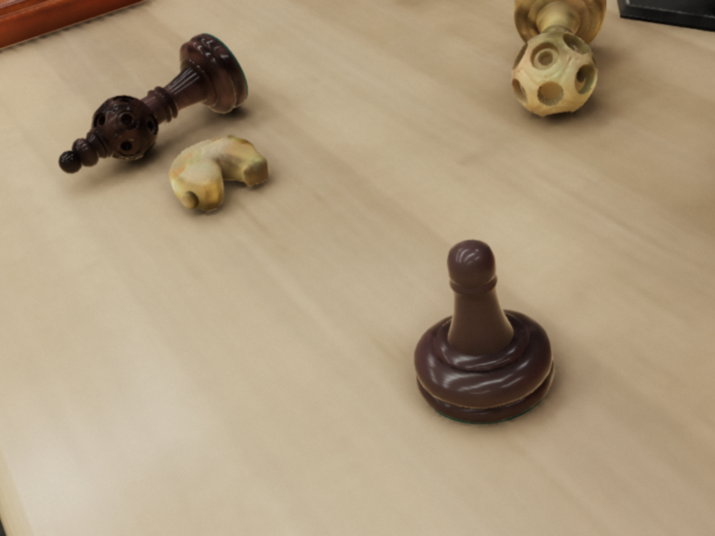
**From the camera, how far is the dark brown pawn at column 467, row 349? Use inches. A rough figure will do. Return JSON.**
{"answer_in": 8}

**The point at column 92, row 374 and the point at column 623, row 157: which one is nearer to the camera? Return JSON.**
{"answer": "point at column 92, row 374"}

**In this picture, how far from the camera is the point at column 685, row 24? Use inches. A rough figure will do. Return JSON.**
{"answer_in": 14}

**How far back from the lens is the point at column 685, row 64? Use inches. A rough figure will do. Return JSON.**
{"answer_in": 13}

**farther from camera: the point at column 187, row 410 or the point at column 620, row 477? Return JSON.**
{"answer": "point at column 187, row 410"}

**What is the depth value of the point at column 343, row 301? Use inches. A rough figure will do. Return JSON.**
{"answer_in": 10}

